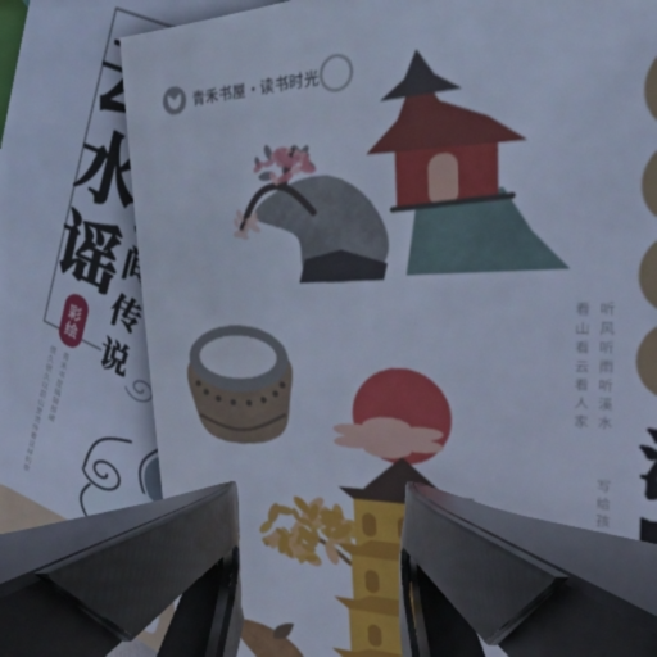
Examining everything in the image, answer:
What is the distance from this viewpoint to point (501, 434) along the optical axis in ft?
0.424

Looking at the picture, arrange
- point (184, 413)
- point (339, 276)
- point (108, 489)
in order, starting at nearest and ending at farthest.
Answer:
1. point (339, 276)
2. point (184, 413)
3. point (108, 489)

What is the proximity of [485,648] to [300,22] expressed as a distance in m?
0.170

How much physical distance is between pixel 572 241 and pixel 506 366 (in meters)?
0.032

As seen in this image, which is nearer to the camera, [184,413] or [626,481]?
[626,481]

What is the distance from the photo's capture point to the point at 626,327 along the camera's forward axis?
0.381ft

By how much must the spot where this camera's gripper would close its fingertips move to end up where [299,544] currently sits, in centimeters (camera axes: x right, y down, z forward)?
(-0.7, 3.0, 6.1)

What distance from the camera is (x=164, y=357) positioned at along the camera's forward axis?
15.6 cm

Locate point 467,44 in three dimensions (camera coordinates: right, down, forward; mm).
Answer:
(32, -64, 118)

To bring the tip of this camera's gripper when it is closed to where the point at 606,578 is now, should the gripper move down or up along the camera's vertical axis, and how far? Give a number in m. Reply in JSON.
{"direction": "up", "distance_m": 0.018}

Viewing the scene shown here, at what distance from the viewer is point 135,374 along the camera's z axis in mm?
168

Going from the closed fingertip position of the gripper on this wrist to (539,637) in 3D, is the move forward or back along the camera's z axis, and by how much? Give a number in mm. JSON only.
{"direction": "back", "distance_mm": 54}

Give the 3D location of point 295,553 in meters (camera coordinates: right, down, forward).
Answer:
(-0.010, 0.066, 0.154)

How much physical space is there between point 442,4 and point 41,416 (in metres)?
0.176

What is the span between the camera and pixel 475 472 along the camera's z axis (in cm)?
13.3

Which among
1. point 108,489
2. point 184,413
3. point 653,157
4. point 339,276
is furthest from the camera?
point 108,489

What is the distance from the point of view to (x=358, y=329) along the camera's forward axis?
0.450 ft

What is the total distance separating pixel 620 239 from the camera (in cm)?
11.4

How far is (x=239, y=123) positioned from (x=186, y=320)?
5.7 cm

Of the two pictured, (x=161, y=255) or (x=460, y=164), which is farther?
(x=161, y=255)

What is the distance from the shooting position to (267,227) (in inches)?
5.55

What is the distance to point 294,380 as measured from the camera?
14.5 centimetres

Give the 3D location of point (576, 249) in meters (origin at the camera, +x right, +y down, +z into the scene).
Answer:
(0.056, -0.018, 0.117)

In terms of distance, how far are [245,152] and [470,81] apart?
2.33 inches

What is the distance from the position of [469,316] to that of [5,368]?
160mm

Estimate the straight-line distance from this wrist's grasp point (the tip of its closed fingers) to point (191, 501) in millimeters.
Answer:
30
